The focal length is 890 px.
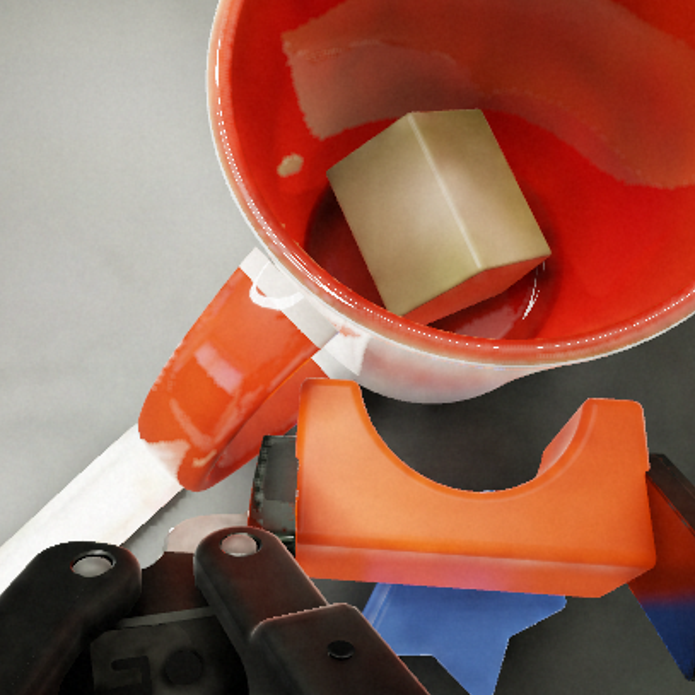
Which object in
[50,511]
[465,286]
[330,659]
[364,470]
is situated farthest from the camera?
[50,511]

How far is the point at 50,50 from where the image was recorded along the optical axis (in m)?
0.254

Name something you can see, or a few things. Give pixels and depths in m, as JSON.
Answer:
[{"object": "beige block", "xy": [419, 171], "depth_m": 0.200}, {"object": "orange arch block", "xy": [449, 530], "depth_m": 0.147}]

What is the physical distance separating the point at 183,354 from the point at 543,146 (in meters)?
0.115

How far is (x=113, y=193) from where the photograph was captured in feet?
0.808

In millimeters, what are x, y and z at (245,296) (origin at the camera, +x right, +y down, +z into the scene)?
(-16, -8, 142)

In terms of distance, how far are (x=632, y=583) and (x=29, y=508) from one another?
0.494 feet

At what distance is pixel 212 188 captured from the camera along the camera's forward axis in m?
0.247

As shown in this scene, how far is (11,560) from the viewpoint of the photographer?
0.730 ft

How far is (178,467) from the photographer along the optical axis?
0.159 m

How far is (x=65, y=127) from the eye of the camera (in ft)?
0.820

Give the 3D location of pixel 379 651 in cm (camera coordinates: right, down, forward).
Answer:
(0.3, 3.1, 9.1)

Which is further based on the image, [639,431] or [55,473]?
[55,473]

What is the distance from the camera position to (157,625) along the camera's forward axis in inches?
4.34

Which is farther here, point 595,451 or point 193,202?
point 193,202

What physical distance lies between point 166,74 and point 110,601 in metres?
0.185

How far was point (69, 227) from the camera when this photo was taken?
0.244 m

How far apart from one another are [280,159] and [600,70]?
67 millimetres
